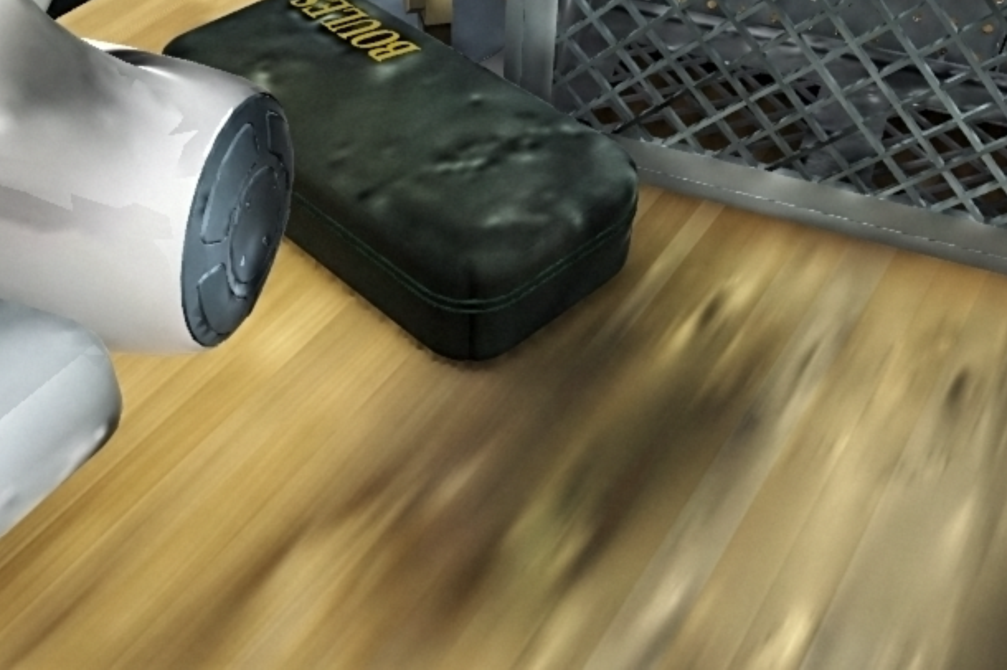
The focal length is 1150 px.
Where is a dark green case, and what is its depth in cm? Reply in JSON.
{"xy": [499, 223], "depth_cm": 61.8}
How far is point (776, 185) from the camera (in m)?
0.730
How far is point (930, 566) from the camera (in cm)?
55.4
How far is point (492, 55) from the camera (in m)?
0.878
